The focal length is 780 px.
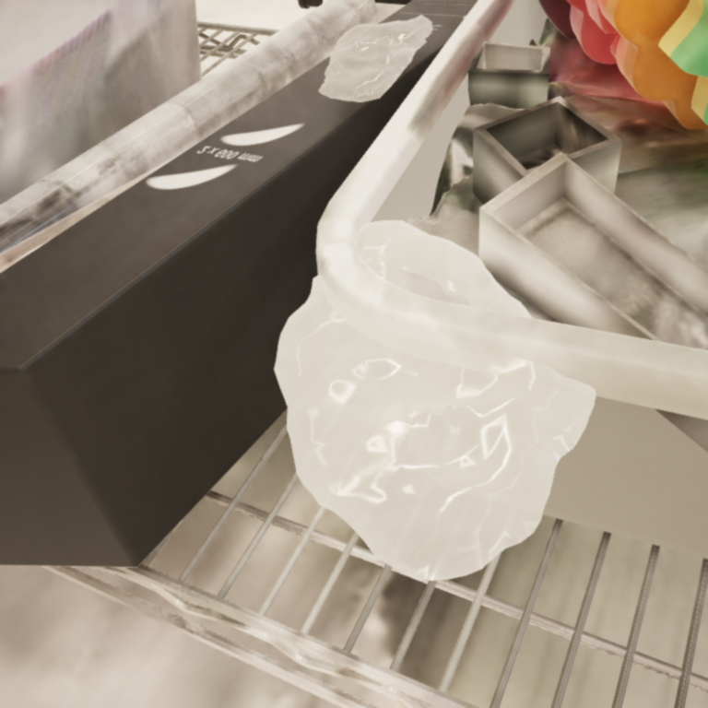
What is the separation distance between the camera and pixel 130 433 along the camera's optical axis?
0.294 meters

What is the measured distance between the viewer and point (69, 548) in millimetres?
314

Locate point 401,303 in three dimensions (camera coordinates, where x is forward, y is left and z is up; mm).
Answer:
(240, -15, 16)

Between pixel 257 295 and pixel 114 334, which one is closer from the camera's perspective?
pixel 114 334

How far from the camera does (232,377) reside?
13.18 inches

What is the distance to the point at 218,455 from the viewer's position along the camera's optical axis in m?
0.342

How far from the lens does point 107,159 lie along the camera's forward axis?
0.489 m

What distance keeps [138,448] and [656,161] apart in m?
0.234

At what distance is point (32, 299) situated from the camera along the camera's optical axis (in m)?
0.276

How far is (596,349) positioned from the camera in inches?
8.58

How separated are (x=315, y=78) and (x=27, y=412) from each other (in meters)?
0.225

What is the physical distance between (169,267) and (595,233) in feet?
0.499

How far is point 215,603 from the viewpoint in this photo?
32.4 centimetres

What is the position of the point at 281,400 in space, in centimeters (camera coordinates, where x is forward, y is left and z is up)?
(36.9, 3.4, -2.2)

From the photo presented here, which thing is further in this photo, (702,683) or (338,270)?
(702,683)

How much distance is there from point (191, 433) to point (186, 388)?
0.022m
